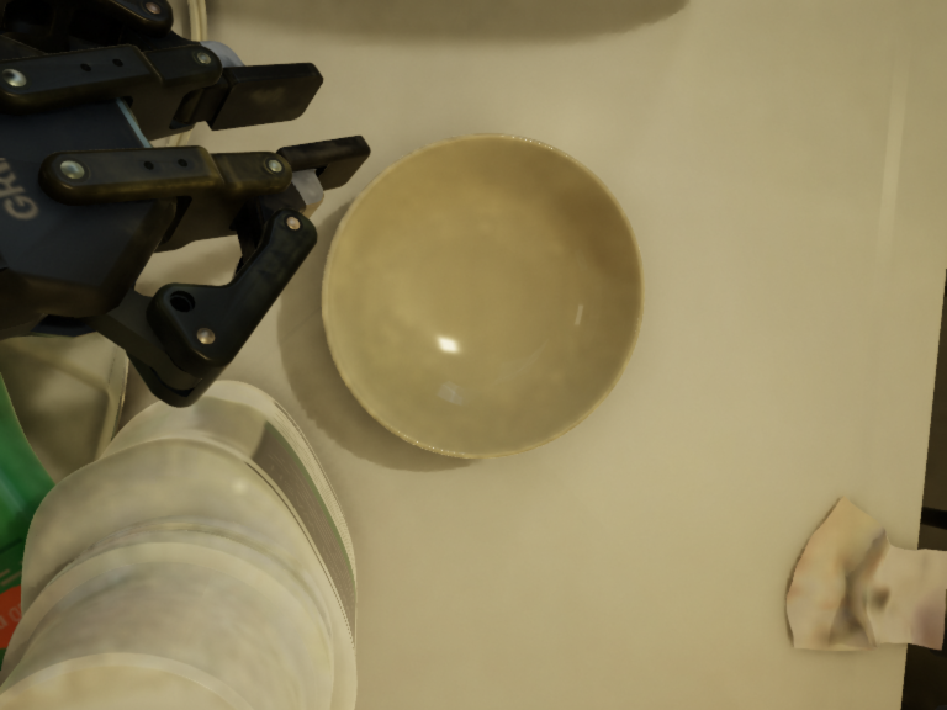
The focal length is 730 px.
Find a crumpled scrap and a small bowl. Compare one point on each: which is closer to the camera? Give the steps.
Crumpled scrap: at (844, 568), depth ~ 41.3 cm
Small bowl: at (459, 264), depth ~ 35.9 cm
Comparison: 35.9 < 41.3
Answer: small bowl
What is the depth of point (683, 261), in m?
0.39
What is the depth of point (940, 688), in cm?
76.2
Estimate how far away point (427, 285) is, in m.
0.36
